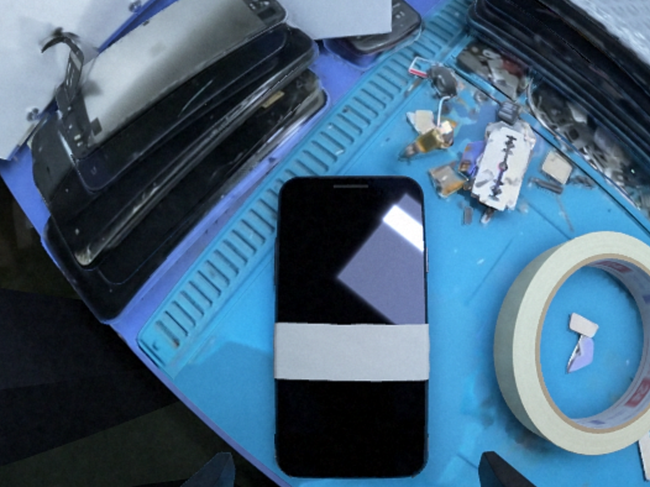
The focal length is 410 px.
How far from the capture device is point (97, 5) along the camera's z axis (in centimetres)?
18.8

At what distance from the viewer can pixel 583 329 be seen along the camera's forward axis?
17.1cm

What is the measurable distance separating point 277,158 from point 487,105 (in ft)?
0.376

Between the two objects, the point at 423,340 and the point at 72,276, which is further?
the point at 72,276

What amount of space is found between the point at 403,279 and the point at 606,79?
0.149 m

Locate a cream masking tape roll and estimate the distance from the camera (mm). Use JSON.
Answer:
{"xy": [515, 359], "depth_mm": 152}

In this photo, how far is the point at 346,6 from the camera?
0.201 m

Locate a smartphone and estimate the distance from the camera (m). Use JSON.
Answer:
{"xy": [342, 271], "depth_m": 0.182}

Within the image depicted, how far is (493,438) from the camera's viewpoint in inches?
6.68

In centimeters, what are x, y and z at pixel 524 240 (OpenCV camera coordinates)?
(9.7, -0.1, 18.6)

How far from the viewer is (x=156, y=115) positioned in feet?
0.632

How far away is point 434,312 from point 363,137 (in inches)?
3.59

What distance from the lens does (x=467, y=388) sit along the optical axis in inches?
6.91

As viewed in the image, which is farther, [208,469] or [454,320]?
[454,320]

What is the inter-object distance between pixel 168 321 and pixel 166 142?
88 mm

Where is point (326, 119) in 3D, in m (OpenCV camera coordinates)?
(0.001, -0.063, 0.204)

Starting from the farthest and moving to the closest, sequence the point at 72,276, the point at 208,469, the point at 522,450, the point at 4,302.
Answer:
the point at 4,302, the point at 72,276, the point at 522,450, the point at 208,469

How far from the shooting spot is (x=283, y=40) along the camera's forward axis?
194mm

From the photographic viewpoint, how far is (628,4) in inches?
5.30
